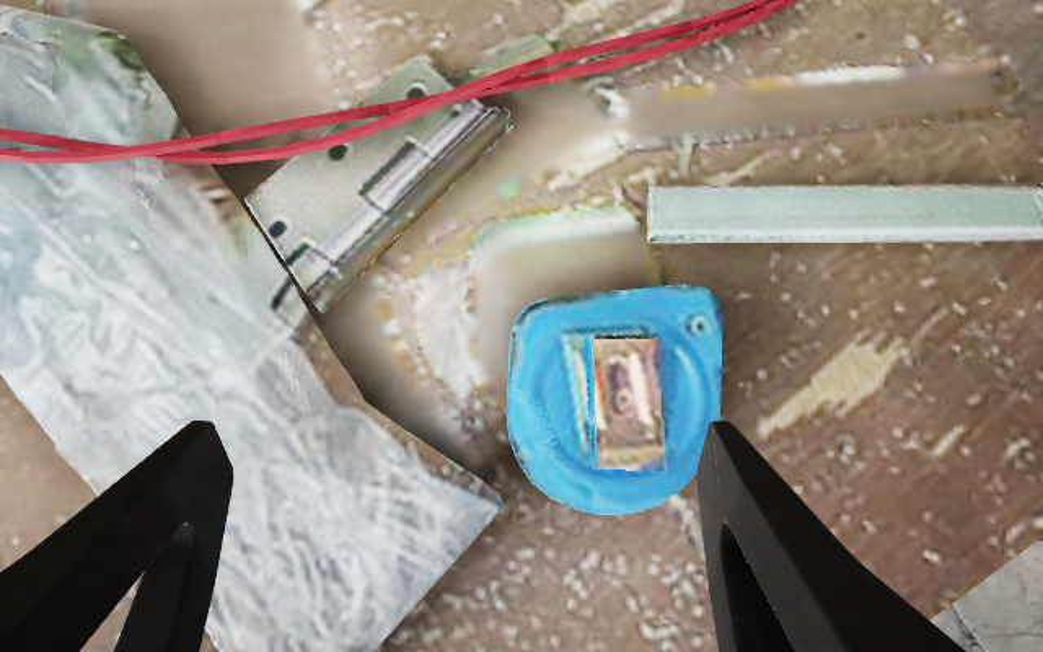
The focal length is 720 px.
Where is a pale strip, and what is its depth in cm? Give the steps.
Location: (1007, 222)
Opposite edges: (844, 184), (845, 242)
Apparent size = √((845 - 844)² + (242 - 184)²) = 58 px
Physical size ≈ 1.7 cm
Distance = focal length × physical size / apparent size = 720 × 1.7 / 58 = 21.1 cm
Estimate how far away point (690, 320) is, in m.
0.18
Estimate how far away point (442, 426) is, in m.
0.20
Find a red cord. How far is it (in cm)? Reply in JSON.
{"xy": [752, 13], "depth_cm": 21.0}
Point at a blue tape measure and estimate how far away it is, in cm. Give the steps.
Location: (616, 383)
Opposite edges: (615, 290), (615, 514)
Apparent size = 514 - 290 = 224 px
Physical size ≈ 5.4 cm
Distance = focal length × physical size / apparent size = 720 × 5.4 / 224 = 17.4 cm
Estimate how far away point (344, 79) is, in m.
0.21
